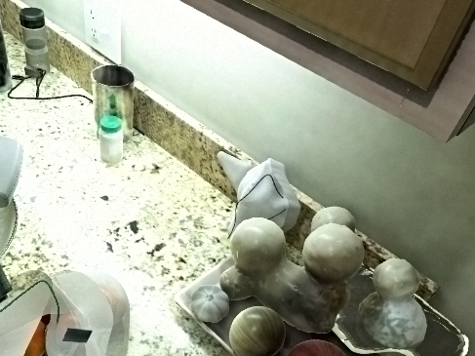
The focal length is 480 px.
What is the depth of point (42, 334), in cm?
66.6
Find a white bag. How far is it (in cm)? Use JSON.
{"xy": [95, 326], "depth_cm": 64.5}
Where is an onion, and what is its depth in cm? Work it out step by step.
Pixel: (265, 326)
Opposite edges: (229, 333), (285, 333)
Apparent size = 285 − 229 = 56 px
Real size ≈ 7.9 cm
Distance from the camera = focal length × real size / apparent size = 480 × 7.9 / 56 = 67.7 cm
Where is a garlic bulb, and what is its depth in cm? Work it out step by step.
Pixel: (217, 302)
Opposite edges: (196, 289), (223, 316)
Apparent size = √((223 − 196)² + (316 − 289)²) = 38 px
Real size ≈ 5.8 cm
Distance from the camera = focal length × real size / apparent size = 480 × 5.8 / 38 = 73.3 cm
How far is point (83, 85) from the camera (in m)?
1.18
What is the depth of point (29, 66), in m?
1.18
